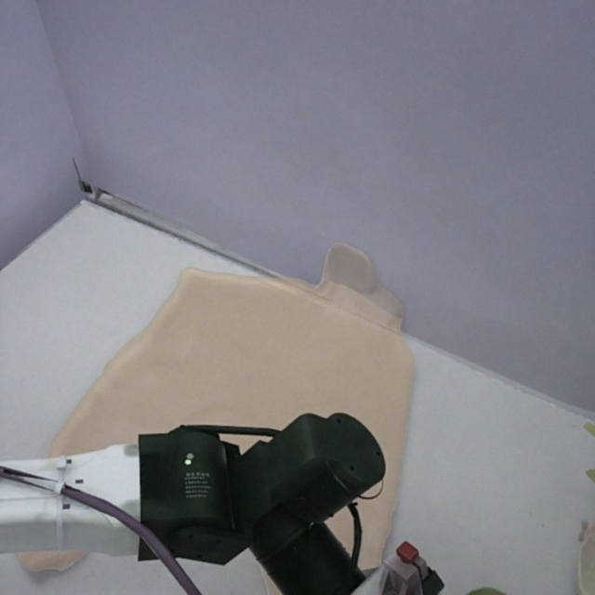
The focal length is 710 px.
(1) What's the range from the camera to the surface at (39, 312), in cm? Just the number.
Solution: 102.6
(2) Could you estimate how much farther the surface at (61, 244) is from the camera than the surface at (75, 574), in cm? Just the number.
Solution: 35.9
(3) how far apart the surface at (61, 244) and the surface at (251, 268)
(in cm) Just the number.
Solution: 30.6
(4) Tell me if the surface at (142, 280) is beyond 170 cm from the camera. Answer yes or no.
Solution: no
(5) depth from camera for the surface at (92, 249)
(in cm) Just the number.
Solution: 111.3
(6) So how far is the surface at (92, 249) from the surface at (39, 312), in cm? Just the number.
Solution: 14.1
(7) Estimate the distance from the camera to the surface at (532, 505). (in cm) Just the number.
Solution: 79.8
(8) Less than 240 cm between the lens and the surface at (251, 268)? Answer yes or no.
Solution: yes
